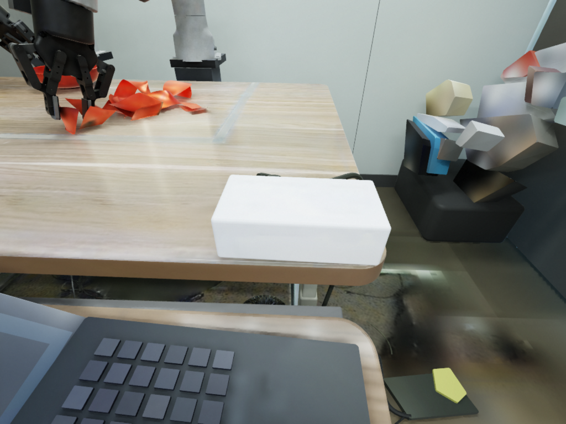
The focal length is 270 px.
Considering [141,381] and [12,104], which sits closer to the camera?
[141,381]

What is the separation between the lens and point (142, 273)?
245 mm

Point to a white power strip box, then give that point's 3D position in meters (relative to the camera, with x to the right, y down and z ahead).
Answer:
[362, 227], at (0.060, 0.012, 0.204)

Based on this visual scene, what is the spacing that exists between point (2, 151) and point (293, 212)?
480 mm

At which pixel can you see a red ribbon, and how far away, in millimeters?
(147, 100), 514 millimeters

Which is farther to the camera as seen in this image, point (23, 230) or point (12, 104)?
point (12, 104)

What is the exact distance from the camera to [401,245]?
151.4 cm

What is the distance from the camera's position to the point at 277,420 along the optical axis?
0.160 metres

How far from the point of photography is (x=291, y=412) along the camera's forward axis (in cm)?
16.3

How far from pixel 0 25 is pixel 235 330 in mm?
959

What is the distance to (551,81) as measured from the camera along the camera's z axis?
3.198 feet

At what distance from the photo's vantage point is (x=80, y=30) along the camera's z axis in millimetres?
410

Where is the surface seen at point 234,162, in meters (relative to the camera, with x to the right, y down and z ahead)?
(-0.070, -0.072, 0.389)

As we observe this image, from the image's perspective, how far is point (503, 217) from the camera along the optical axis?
1413 mm

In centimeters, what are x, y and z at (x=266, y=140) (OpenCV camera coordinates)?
(-2.8, -12.0, 45.5)

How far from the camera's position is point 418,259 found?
1428mm

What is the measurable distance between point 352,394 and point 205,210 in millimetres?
213

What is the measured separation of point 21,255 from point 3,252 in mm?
18

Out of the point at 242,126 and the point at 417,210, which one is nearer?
the point at 242,126
